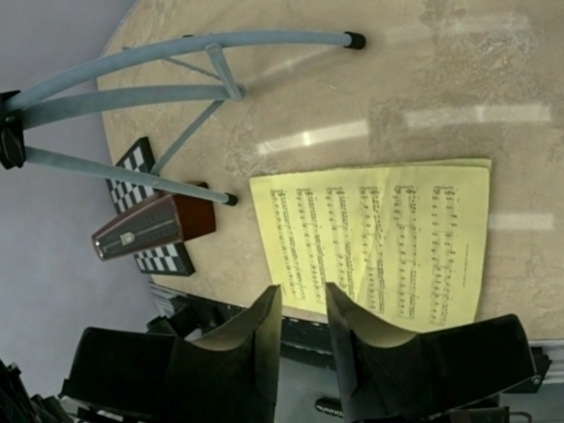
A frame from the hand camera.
Q: Robot self-check: advance 10in in gripper direction; still short of the metronome at pixel (110, 246)?
A: Nope.
Q: Robot self-check: advance 2in in gripper direction; still short of the yellow sheet music at pixel (462, 162)?
A: Yep.
Q: Robot self-check: advance 4in in gripper direction; still short of the brown wooden metronome at pixel (198, 215)?
A: Yep.
